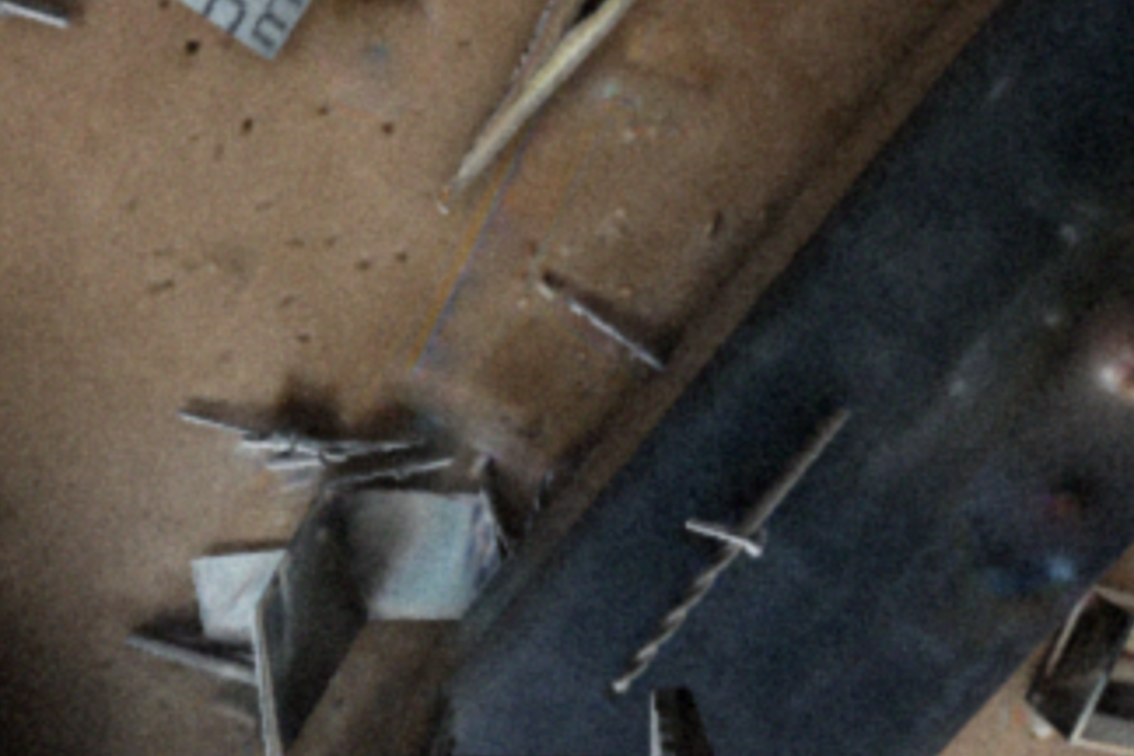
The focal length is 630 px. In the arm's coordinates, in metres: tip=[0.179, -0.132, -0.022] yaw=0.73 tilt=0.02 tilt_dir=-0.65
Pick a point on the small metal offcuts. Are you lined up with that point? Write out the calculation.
Small metal offcuts: pixel (306, 628)
Going straight down, the gripper lands at: (565, 642)
Gap right in the image ≈ -0.070 m
Gap up in the image ≈ -0.007 m (as if seen from straight overhead; perspective puts the point's pixel above the landing spot)
Image right, in the arm's axes = (cos(yaw), sin(yaw)) = (cos(0.73), sin(0.73)) = (0.745, 0.667)
Image up, in the arm's axes = (-sin(yaw), cos(yaw)) = (-0.667, 0.745)
Move = gap right × image right + gap up × image up = -0.070 × (0.745, 0.667) + (-0.007) × (-0.667, 0.745) = (-0.047, -0.052) m
Target = tip + move = (0.179, -0.132) + (-0.047, -0.052) = (0.132, -0.184) m
Distance to move = √((-0.047)² + (-0.052)²) = 0.070 m
Lined up (within 0.02 m)? 0.070 ≥ 0.02, so no
